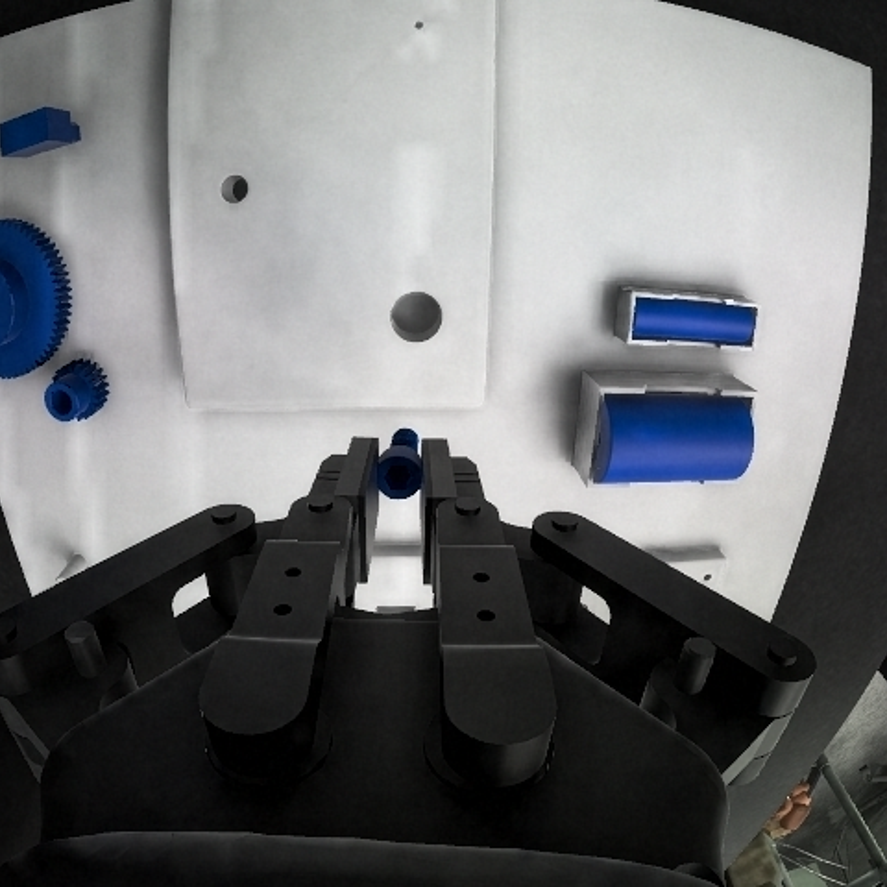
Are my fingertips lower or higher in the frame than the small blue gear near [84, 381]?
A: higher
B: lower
B
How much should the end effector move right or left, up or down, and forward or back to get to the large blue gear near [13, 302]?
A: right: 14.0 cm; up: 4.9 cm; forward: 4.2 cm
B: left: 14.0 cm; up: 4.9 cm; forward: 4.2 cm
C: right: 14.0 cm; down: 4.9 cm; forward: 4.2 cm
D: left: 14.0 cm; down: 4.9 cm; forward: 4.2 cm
B
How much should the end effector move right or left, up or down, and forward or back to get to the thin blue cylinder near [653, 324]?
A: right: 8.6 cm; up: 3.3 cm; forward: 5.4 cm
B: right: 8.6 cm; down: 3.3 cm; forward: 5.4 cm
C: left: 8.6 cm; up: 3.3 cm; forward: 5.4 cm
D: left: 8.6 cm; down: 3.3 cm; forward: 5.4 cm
A
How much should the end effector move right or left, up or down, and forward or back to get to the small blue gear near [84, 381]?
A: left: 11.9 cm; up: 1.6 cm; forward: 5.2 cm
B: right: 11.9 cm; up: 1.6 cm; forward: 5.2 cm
A
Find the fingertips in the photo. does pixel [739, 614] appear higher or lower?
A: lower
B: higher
A
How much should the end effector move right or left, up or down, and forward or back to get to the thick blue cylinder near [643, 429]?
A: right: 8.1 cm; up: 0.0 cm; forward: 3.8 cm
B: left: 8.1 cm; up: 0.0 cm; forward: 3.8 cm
A
